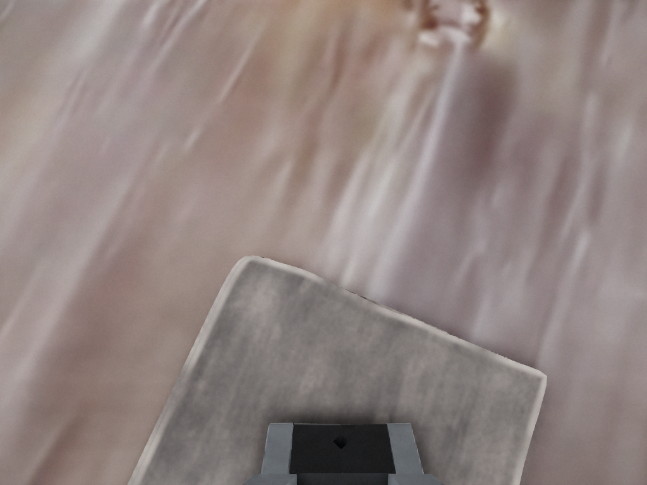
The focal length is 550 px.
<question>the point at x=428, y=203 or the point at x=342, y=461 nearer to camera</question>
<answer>point at x=342, y=461</answer>
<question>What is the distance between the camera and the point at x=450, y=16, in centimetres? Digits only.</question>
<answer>15.1</answer>
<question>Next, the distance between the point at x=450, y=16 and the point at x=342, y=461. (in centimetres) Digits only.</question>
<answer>11.7</answer>
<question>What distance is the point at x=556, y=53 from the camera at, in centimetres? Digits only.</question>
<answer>14.8</answer>
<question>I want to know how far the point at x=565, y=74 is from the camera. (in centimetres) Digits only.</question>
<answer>14.7</answer>
